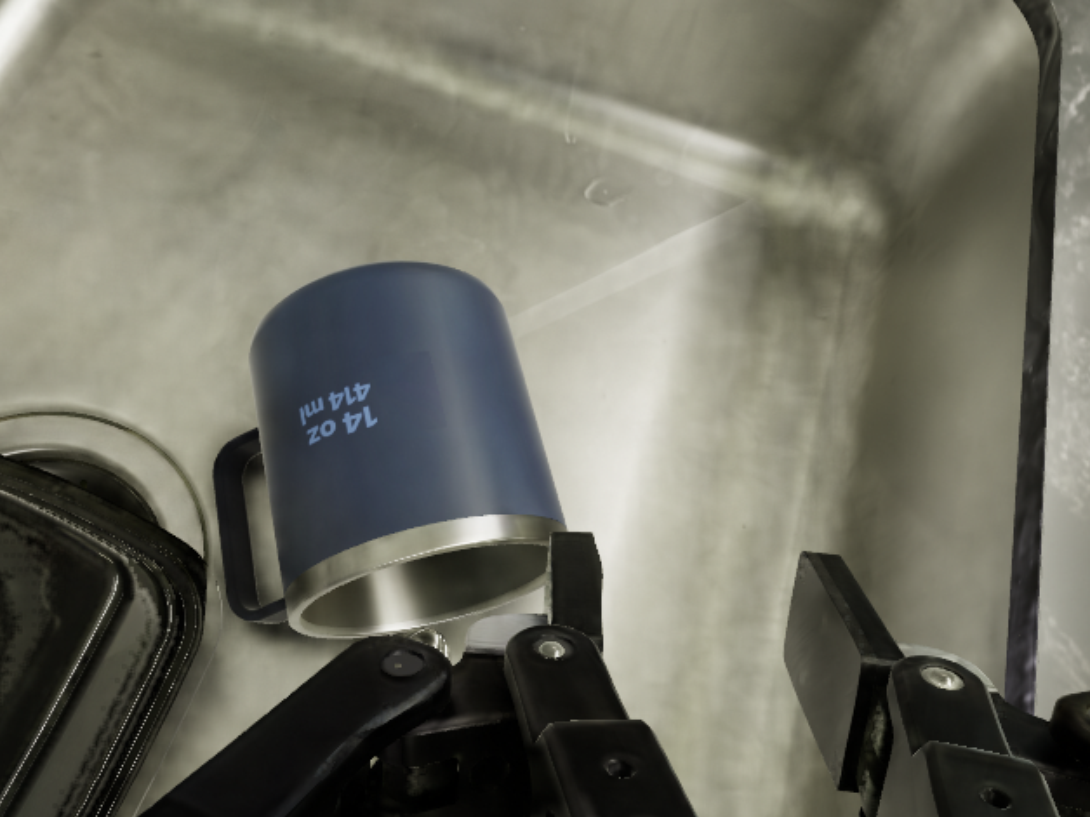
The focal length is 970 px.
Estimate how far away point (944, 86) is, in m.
0.37
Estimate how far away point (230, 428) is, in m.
0.36
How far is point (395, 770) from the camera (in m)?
0.12
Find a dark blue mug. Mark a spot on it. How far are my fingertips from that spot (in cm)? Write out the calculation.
Where the fingertips would meet: pixel (688, 592), depth ≈ 17.0 cm
Dark blue mug: pixel (444, 478), depth ≈ 27.1 cm
Ahead = object depth - fingertip depth = 27.1 - 17.0 = 10.1 cm
Right of the fingertips ≈ -5.4 cm
Down from the fingertips ≈ -1.4 cm
Total distance = sqrt(ahead^2 + right^2 + down^2) = sqrt(10.1^2 + (-5.4)^2 + (-1.4)^2) = 11.5 cm
